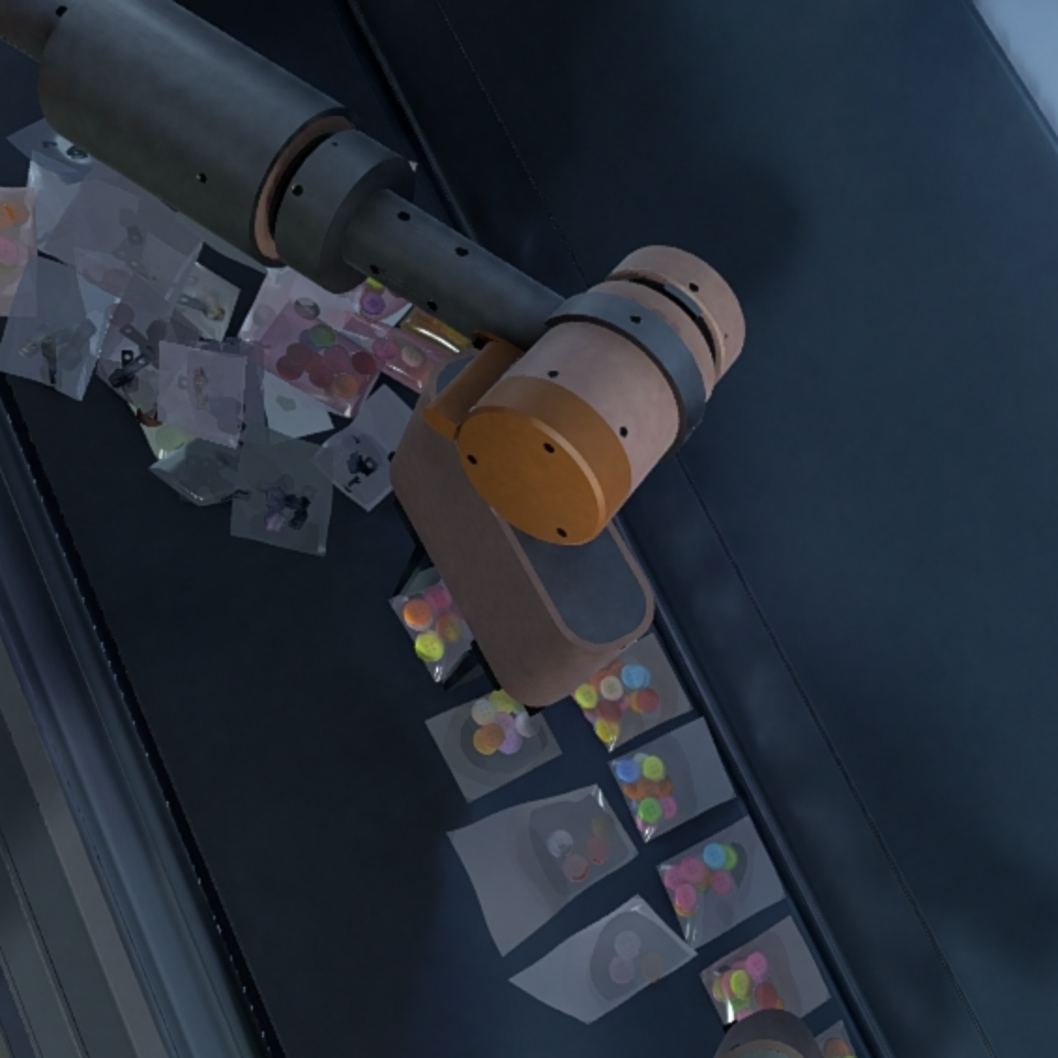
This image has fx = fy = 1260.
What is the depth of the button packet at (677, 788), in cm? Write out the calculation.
Real size: about 5.0 cm
Opposite edges: (654, 740), (692, 818)
Size in pixels = sqrt((692 - 654)^2 + (818 - 740)^2) = 87 px
Distance from the camera = focal length * real size / size in pixels = 1260 * 5.0 / 87 = 72.4 cm
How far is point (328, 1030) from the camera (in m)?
0.599
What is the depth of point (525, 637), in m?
0.543
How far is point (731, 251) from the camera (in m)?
0.649
